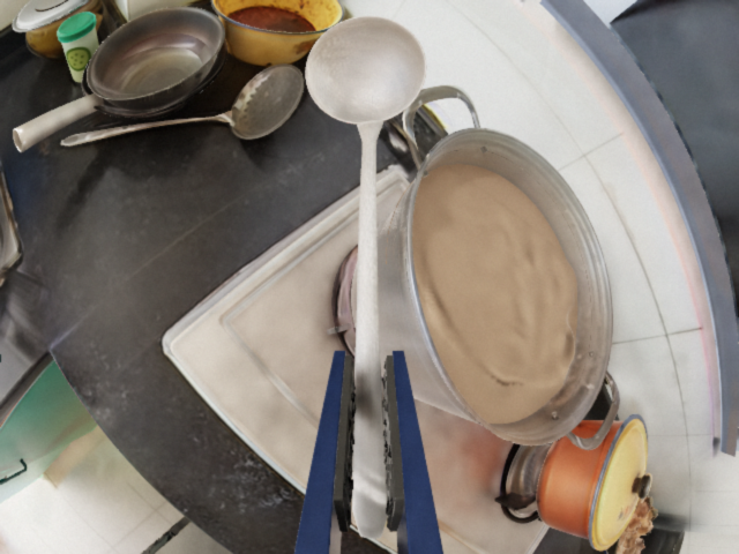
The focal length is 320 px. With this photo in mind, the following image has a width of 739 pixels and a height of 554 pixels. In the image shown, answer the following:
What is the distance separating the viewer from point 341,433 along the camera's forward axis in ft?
0.241

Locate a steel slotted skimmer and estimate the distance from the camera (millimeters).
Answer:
[284, 80], 356 millimeters

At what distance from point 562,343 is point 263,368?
30.6cm

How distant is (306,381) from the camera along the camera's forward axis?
13.19 inches

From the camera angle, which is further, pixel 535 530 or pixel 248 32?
pixel 535 530

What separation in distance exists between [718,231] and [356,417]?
39.0 cm

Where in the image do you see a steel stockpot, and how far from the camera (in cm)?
[485, 341], 23.6 cm

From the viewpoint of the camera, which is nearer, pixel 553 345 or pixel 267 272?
pixel 553 345

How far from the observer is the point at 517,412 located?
0.233 m

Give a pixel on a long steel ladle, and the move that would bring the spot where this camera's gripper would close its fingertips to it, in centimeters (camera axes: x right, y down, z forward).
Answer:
[360, 88], offset (-0.5, -14.3, 5.1)

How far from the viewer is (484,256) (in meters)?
0.257

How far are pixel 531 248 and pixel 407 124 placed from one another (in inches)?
7.09

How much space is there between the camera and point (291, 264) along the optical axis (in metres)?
0.359

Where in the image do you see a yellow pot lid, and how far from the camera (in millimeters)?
(619,499), 258 millimeters

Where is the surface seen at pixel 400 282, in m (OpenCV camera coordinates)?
(0.018, 0.003, 0.191)

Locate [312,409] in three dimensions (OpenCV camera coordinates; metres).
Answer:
(-0.063, 0.147, 0.329)

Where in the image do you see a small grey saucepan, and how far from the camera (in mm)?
[80, 105], 216 mm

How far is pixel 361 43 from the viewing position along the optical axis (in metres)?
0.144

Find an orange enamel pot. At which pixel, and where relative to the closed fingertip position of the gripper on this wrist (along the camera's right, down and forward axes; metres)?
[570,487], offset (0.273, 0.249, 0.197)

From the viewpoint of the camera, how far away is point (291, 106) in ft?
1.132

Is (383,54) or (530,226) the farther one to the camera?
(530,226)

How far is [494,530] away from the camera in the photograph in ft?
1.248

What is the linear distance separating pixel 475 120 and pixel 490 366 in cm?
20.8
